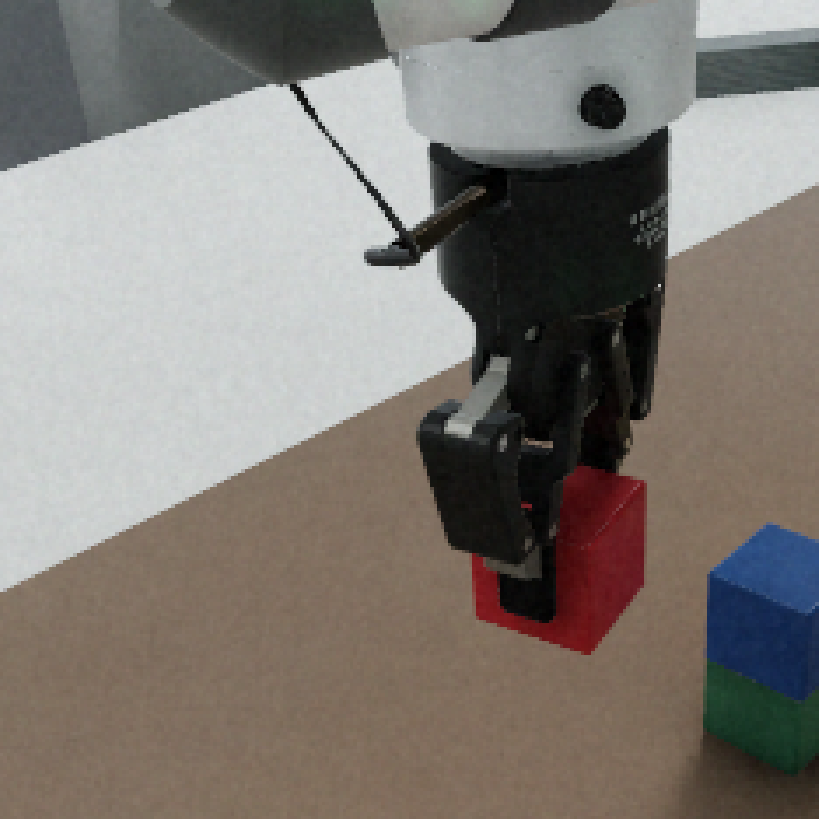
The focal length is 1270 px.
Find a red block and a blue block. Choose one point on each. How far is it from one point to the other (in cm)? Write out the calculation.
Red block: at (617, 530), depth ≈ 46.0 cm
Blue block: at (789, 586), depth ≈ 54.2 cm
Gap in the image plane ≈ 9.3 cm
Depth gap = 54.2 - 46.0 = 8.2 cm
Total distance = √(gap in the image plane² + depth gap²) = √(9.3² + 8.2²) = 12.4 cm
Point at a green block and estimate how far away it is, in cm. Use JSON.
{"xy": [782, 722], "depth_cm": 57.1}
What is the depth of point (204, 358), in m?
1.031
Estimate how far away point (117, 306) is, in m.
1.143
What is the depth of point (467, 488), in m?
0.402
